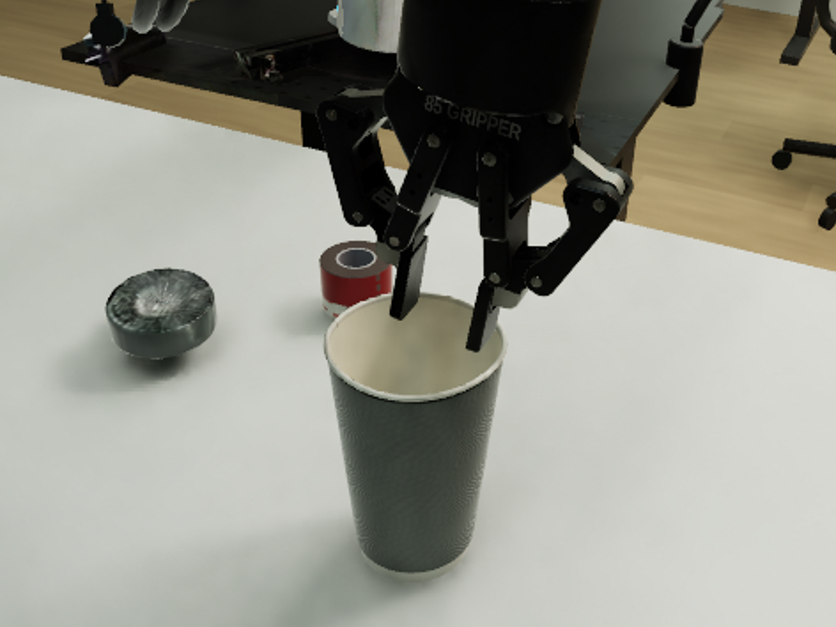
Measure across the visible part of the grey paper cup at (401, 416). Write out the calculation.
True span ≈ 14.8 cm
Edges: (374, 570), (424, 292)
Span in pixels = √((424 − 374)² + (570 − 292)²) = 282 px
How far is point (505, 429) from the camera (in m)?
0.608
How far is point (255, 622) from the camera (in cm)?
47.0
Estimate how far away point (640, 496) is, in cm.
56.4
